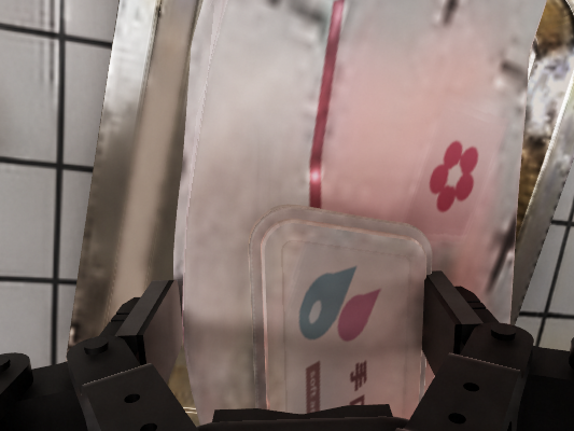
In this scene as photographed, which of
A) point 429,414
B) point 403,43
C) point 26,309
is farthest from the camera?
point 26,309

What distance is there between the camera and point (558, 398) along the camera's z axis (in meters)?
0.101

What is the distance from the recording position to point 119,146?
0.601 ft

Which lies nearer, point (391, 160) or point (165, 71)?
point (391, 160)

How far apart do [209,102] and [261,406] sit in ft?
0.283

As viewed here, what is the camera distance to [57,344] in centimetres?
21.6

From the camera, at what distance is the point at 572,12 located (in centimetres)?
20.2

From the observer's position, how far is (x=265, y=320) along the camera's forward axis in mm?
136

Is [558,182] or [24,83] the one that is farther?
[558,182]

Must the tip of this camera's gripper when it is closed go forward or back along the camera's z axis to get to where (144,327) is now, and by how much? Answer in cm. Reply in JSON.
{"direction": "back", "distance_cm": 3.5}

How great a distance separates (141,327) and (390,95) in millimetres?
88

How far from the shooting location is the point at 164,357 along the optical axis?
0.438ft

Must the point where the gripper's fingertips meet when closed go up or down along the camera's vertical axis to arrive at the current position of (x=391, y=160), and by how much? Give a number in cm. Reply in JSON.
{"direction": "up", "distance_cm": 4.2}

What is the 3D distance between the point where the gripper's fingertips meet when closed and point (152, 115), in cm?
9.0

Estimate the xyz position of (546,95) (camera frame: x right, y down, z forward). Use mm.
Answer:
(112, -52, 216)

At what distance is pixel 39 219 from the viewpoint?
20.2 cm

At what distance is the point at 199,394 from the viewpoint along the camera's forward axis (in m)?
0.146

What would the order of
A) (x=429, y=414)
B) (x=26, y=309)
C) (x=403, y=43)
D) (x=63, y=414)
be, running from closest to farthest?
(x=429, y=414)
(x=63, y=414)
(x=403, y=43)
(x=26, y=309)

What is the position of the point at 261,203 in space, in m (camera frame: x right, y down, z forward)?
(-0.007, -0.003, 0.134)

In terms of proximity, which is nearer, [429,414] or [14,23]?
[429,414]

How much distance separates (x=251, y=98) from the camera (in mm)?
130

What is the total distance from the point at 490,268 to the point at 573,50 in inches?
4.57

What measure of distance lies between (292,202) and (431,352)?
0.056 metres

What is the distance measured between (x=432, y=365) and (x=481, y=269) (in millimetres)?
35

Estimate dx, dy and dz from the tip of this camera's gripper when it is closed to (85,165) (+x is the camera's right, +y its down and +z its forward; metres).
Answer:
(-0.083, -0.047, 0.045)

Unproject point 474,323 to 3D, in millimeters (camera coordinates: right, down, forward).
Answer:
(43, 25, 115)

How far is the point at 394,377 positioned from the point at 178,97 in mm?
129
